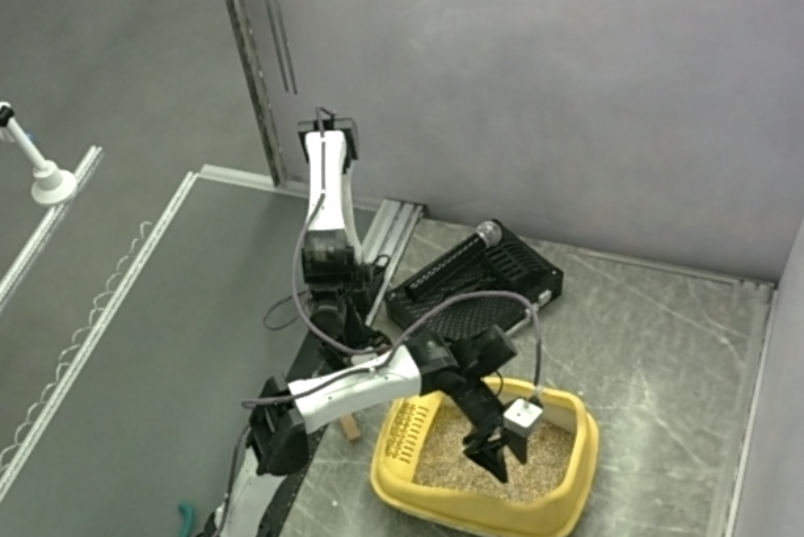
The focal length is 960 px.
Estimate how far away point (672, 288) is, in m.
1.89
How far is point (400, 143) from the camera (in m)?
1.96
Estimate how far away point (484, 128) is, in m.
1.84
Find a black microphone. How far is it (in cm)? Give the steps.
Location: (467, 248)
Endpoints: (409, 297), (498, 227)
Size in pixels = √((498 − 409)² + (297 − 227)²) = 113 px
Physical size ≈ 22.9 cm
Depth = focal length × physical size / size in pixels = 960 × 22.9 / 113 = 194.5 cm
